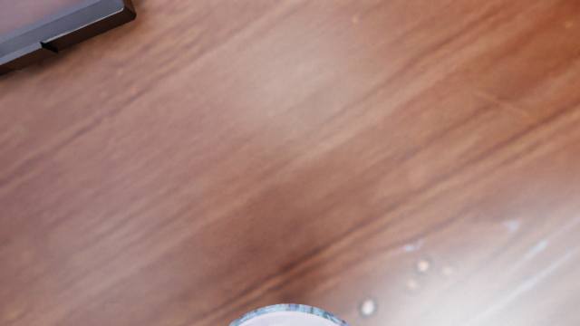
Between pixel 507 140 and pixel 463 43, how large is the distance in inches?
1.31

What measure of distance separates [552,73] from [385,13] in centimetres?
5.5

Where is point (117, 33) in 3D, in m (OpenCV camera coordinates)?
(-0.056, -0.042, 0.128)

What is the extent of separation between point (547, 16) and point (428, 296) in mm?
94

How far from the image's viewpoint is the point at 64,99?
0.426ft

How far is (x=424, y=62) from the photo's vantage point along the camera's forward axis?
0.406 feet

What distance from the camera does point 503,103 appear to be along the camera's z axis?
0.12m

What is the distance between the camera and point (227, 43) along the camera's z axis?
0.13m

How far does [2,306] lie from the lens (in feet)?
0.44

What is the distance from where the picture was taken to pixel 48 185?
0.13 meters

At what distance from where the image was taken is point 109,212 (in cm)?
13.1

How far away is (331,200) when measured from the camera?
127 mm

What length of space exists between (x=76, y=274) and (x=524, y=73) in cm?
15.8

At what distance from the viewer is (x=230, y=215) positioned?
5.06 inches

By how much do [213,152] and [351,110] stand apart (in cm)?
4.6

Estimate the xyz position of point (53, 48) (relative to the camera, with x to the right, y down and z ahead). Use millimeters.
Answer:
(-74, -36, 124)

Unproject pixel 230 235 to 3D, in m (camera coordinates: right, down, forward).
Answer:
(-0.019, 0.024, 0.129)
